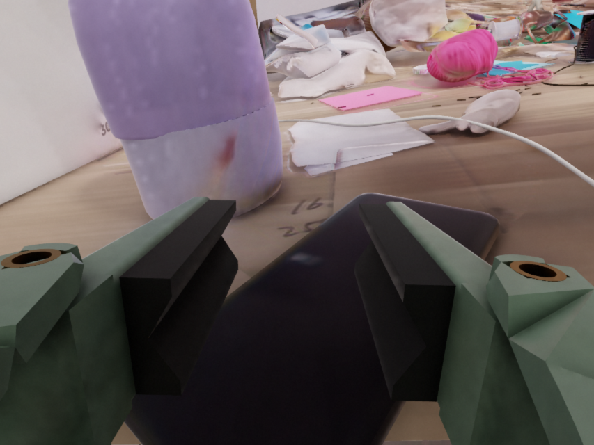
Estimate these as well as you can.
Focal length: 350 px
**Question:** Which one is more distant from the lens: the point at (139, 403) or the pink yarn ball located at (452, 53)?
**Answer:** the pink yarn ball located at (452, 53)

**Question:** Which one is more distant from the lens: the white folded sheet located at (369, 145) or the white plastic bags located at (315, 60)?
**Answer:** the white plastic bags

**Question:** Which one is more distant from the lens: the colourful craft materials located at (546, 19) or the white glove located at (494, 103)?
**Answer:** the colourful craft materials

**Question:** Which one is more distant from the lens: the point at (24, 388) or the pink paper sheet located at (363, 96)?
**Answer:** the pink paper sheet located at (363, 96)

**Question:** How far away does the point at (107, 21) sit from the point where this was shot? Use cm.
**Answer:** ~17.3 cm

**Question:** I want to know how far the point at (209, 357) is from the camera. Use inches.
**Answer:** ~4.8 in

